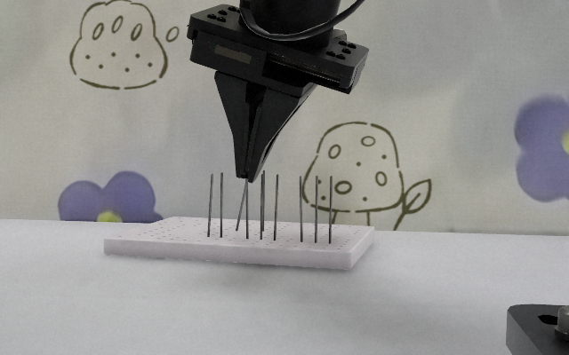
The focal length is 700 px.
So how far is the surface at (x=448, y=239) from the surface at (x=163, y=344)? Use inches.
Somewhere around 14.0 inches.
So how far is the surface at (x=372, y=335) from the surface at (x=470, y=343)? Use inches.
Somewhere around 1.7 inches.
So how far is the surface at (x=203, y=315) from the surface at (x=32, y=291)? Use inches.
Somewhere around 4.3 inches.
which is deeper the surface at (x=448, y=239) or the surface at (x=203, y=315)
My answer is the surface at (x=448, y=239).
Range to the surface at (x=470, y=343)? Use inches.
Its depth is about 12.1 inches.
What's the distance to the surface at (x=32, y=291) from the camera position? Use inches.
It's 15.3 inches away.
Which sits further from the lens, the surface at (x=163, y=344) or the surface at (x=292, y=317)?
It would be the surface at (x=292, y=317).
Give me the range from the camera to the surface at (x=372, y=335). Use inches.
About 12.5 inches.
